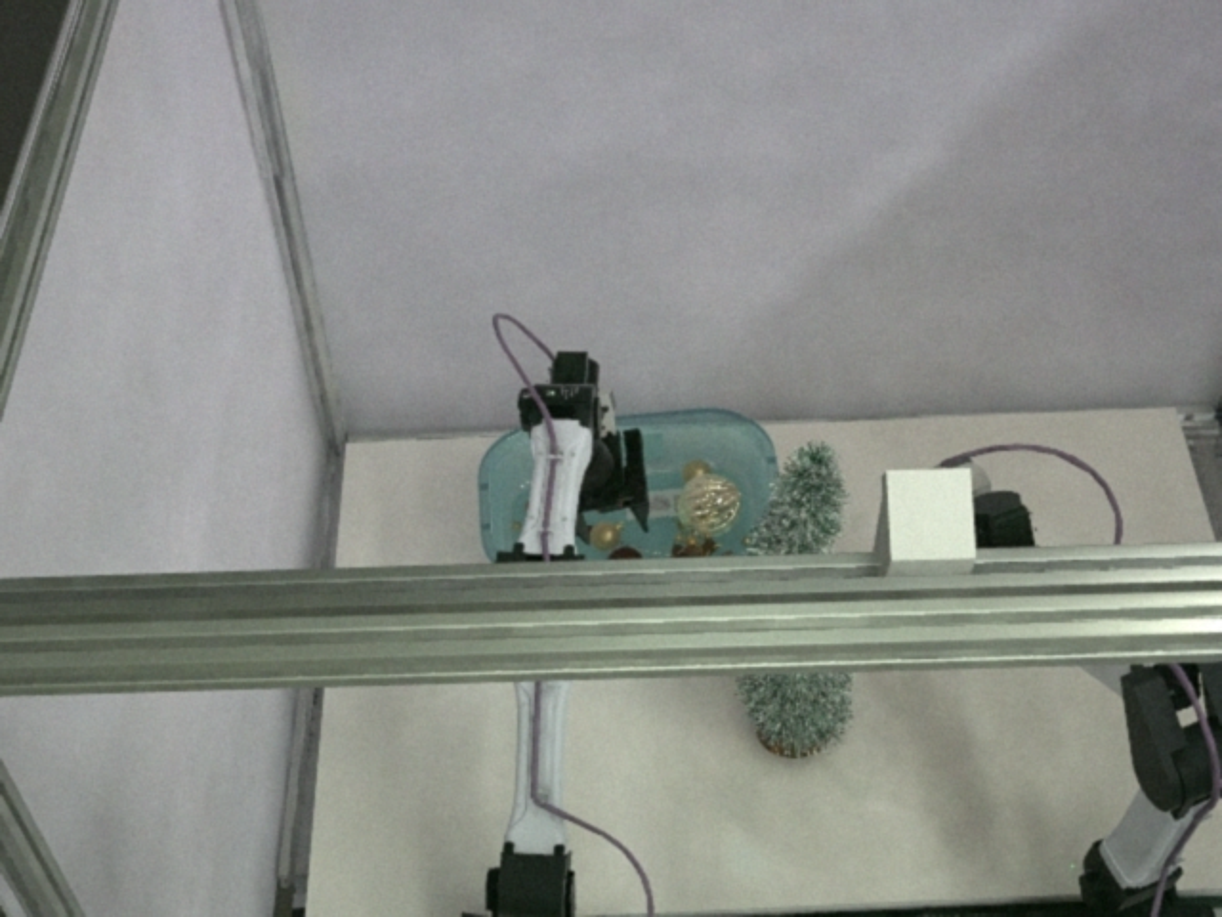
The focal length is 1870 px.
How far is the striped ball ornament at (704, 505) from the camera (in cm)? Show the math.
Physical size ≈ 7.7 cm
Endpoints: (678, 505), (740, 505)
Size in the image = 740 - 678 = 62 px
Depth = focal length × physical size / size in the image = 1870 × 7.7 / 62 = 232.2 cm
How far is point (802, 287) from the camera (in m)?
2.34
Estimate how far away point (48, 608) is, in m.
1.12
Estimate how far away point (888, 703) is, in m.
2.19
